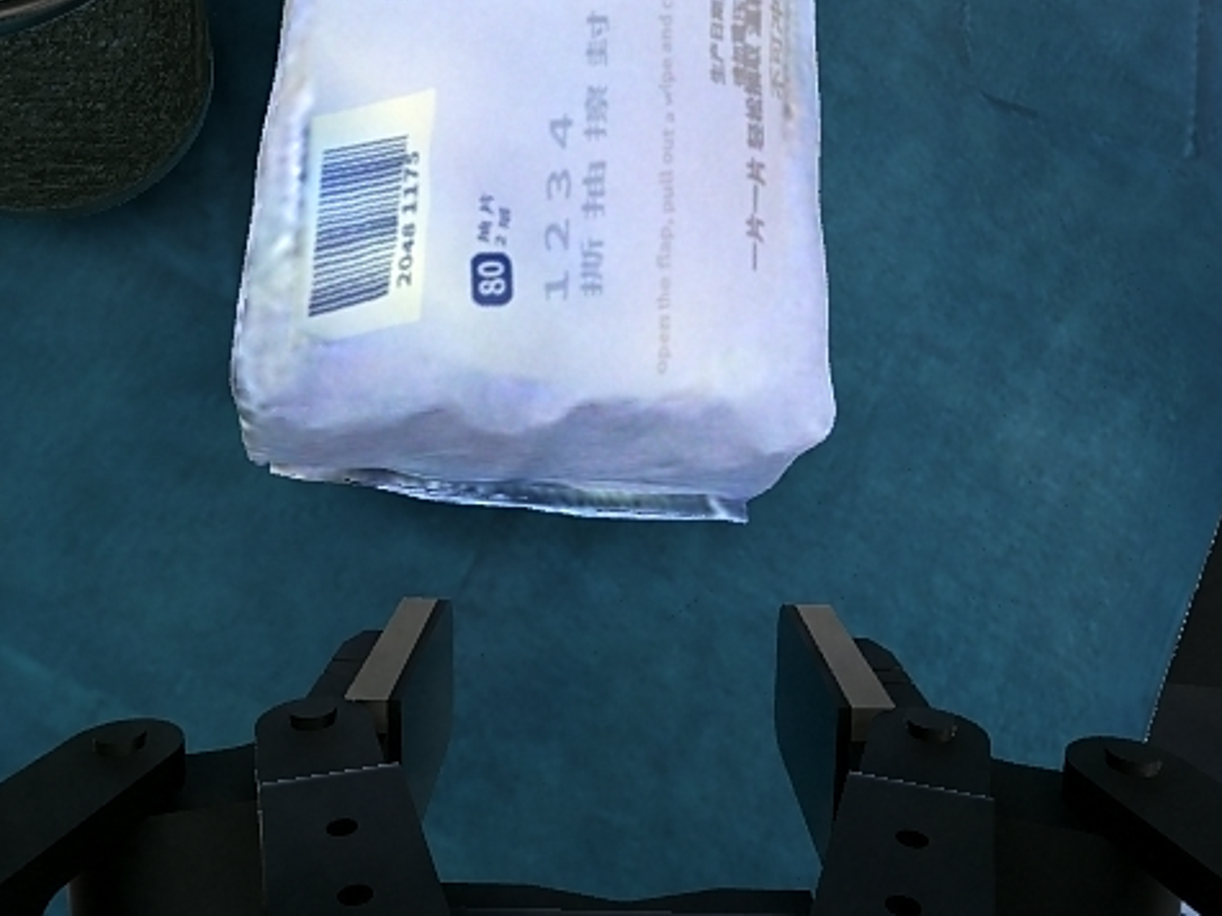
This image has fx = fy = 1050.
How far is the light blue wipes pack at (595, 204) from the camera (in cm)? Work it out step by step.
Real size ≈ 9.9 cm
Edge pixels: (255, 204), (817, 204)
Size in pixels = 817 - 255 = 562 px
Depth = focal length * real size / size in pixels = 1050 * 9.9 / 562 = 18.5 cm
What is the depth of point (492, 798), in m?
0.260
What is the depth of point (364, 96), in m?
0.181
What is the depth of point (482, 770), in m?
0.261
